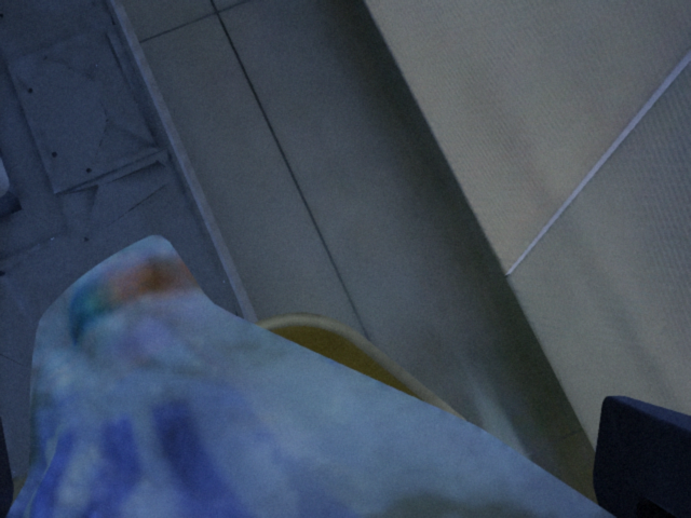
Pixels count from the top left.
(1) camera to the surface at (626, 498) distance pls
In centimetres, please. No need to be exact.
Solution: 9 cm
(2) Tell me the distance from the viewpoint to the surface at (594, 345). In centimetres, please. No need to be exact.
Solution: 55 cm
(3) Would you say the surface at (669, 138) lies more than 30 cm from where the camera is? Yes or no?
Solution: yes
(4) What's the distance between the surface at (46, 268) and the surface at (626, 498) (centimetres)? No need to be exact.
Solution: 53 cm
(5) I'd like to know which is nearer the camera: the surface at (89, 295) or the surface at (46, 268).
Solution: the surface at (89, 295)
